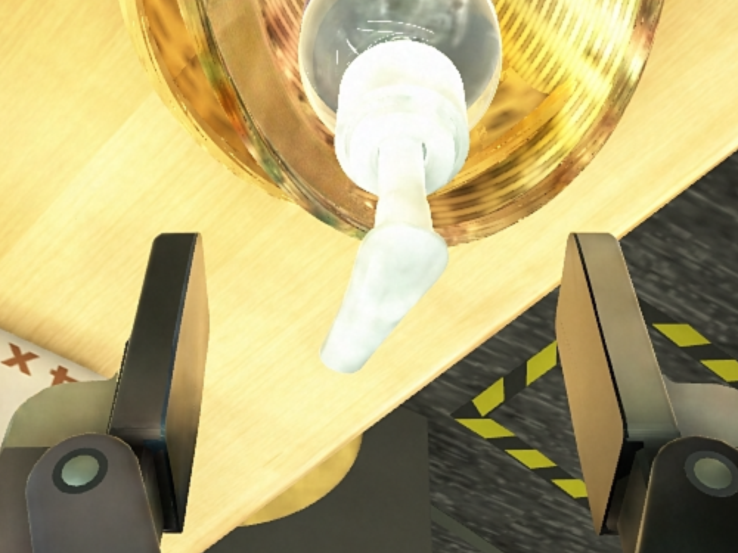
**Measure how far the pump bottle is from the gripper's fingertips.
A: 7.8 centimetres
B: 5.1 centimetres**
B: 5.1 centimetres

**Is pixel (x=301, y=295) on the left or right of the gripper as seen in the photo?
A: right
B: left**
B: left

**Tell me how much farther the gripper must advance to line up with pixel (x=301, y=295).
A: 44.0 centimetres
B: 22.4 centimetres**
B: 22.4 centimetres

